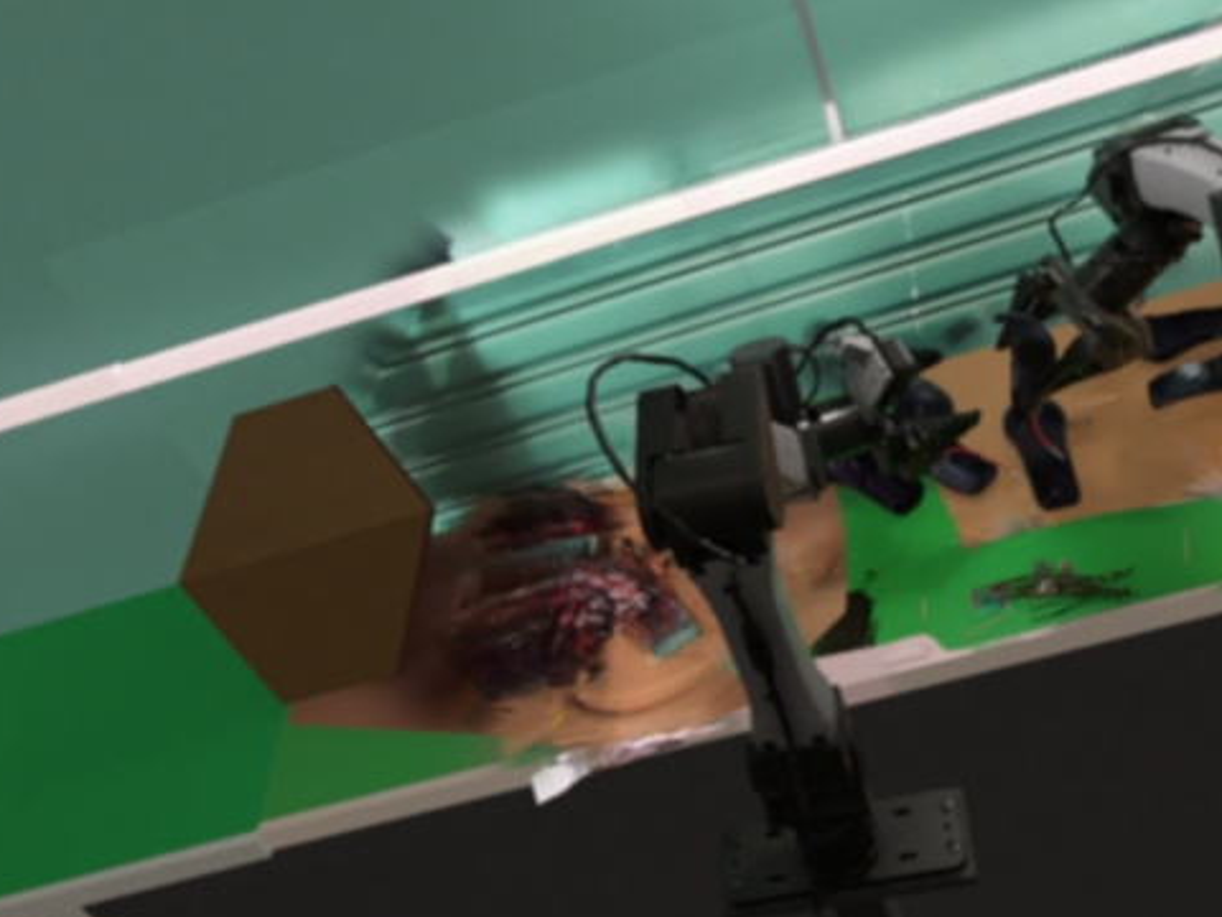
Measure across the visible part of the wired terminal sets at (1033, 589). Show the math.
Real span ≈ 14.2 cm
Endpoints: (973, 589), (1130, 589)
Apparent span = 1130 - 973 = 157 px
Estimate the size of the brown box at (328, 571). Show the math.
Real span ≈ 31.7 cm
Endpoints: (224, 443), (404, 664)
Apparent span = √((404 - 224)² + (664 - 443)²) = 285 px
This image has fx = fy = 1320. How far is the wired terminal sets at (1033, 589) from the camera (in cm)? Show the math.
Depth = focal length · real span / apparent span = 1320 · 14.2 / 157 = 119.4 cm
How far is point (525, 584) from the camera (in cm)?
142.3
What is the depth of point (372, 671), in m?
1.401
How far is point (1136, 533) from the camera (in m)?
1.255
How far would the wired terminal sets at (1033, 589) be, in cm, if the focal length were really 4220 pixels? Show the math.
Depth = focal length · real span / apparent span = 4220 · 14.2 / 157 = 381.7 cm
